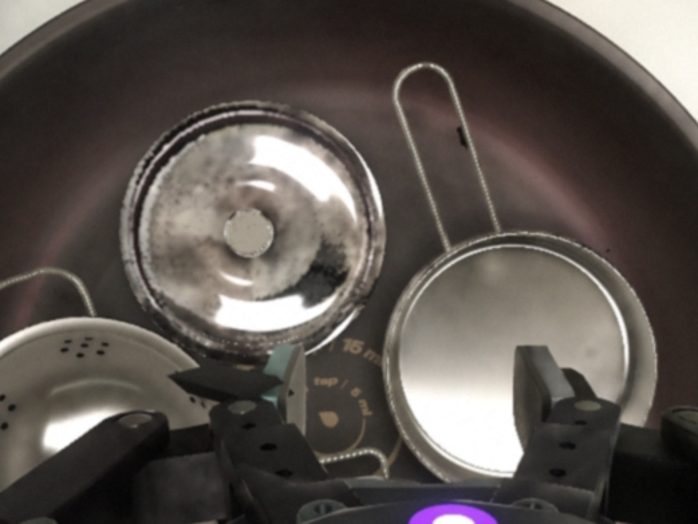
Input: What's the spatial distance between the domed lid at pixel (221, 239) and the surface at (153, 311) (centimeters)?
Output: 3.7
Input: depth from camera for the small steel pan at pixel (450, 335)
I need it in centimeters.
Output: 31.6
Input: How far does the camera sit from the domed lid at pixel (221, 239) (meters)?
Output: 0.306
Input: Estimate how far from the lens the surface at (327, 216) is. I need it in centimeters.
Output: 30.5
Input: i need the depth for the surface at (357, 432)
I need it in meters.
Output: 0.318
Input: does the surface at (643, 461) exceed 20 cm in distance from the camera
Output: no
